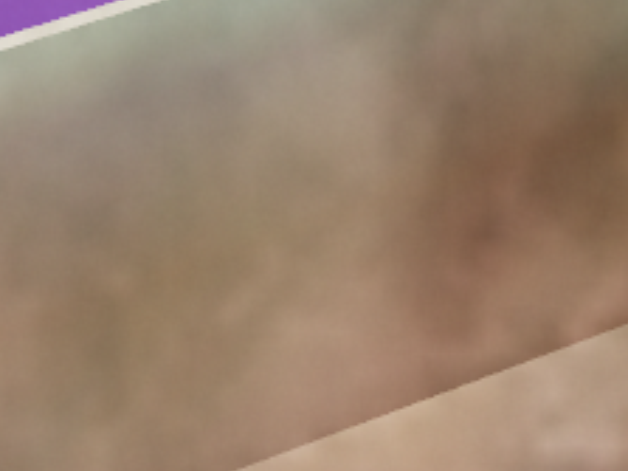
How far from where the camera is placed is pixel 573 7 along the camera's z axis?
0.39 metres

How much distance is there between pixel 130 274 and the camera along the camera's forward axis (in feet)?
1.23

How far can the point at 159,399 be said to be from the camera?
386 mm

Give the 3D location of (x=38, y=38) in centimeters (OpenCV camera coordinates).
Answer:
(-2.3, -1.6, 35.5)

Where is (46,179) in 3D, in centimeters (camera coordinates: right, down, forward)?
(-2.3, -0.5, 36.4)

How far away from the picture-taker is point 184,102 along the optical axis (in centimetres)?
36.8

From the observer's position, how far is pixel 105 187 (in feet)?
1.21

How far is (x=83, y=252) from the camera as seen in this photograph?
1.217 ft

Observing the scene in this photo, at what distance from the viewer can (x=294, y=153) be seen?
14.92 inches

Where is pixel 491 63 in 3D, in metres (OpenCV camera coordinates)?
(0.016, -0.016, 0.387)

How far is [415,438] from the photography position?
1.336ft

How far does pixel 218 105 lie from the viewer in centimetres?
37.1
